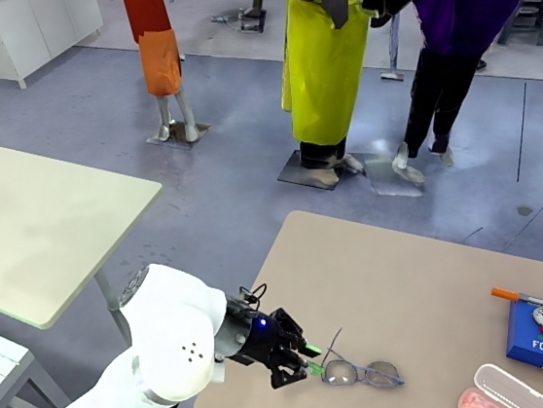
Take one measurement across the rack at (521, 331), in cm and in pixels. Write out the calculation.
True size ≈ 13.3 cm
Edges: (524, 294), (524, 362)
Apparent size = 362 − 294 = 68 px
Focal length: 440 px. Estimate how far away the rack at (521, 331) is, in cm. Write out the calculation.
Distance from the camera = focal length × true size ÷ apparent size = 440 × 13.3 ÷ 68 = 86.1 cm
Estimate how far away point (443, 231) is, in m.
2.26
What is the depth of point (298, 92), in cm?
233.9
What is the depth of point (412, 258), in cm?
101.4
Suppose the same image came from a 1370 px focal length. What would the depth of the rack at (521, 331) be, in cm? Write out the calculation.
Distance from the camera = focal length × true size ÷ apparent size = 1370 × 13.3 ÷ 68 = 268.0 cm
